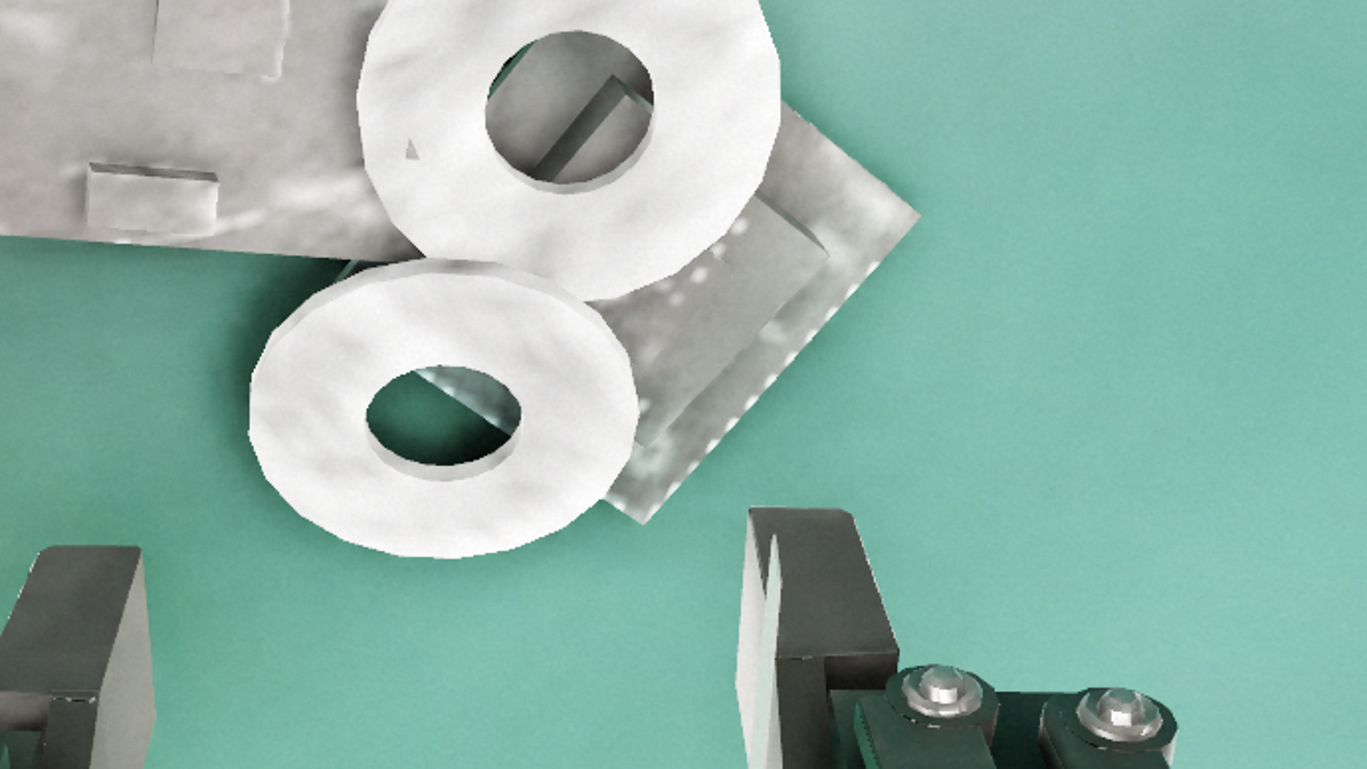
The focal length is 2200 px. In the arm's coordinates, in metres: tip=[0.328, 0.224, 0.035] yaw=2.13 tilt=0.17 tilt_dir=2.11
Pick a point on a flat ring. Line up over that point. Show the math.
Flat ring: at (381, 329)
Where the gripper would land: (375, 376)
Gap right in the image ≈ -0.001 m
Gap up in the image ≈ 0.010 m
Image right, in the arm's axes = (cos(yaw), sin(yaw)) = (cos(2.13), sin(2.13)) = (-0.531, 0.848)
Image up, in the arm's axes = (-sin(yaw), cos(yaw)) = (-0.848, -0.531)
Move = gap right * image right + gap up * image up = -0.001 * (-0.531, 0.848) + 0.010 * (-0.848, -0.531) = (-0.008, -0.006) m
New position = tip + move = (0.328, 0.224) + (-0.008, -0.006) = (0.320, 0.218) m
Distance to move = sqrt((-0.008)^2 + (-0.006)^2) = 0.010 m
Lined up to begin with (within 0.02 m)? 0.010 < 0.02, so yes
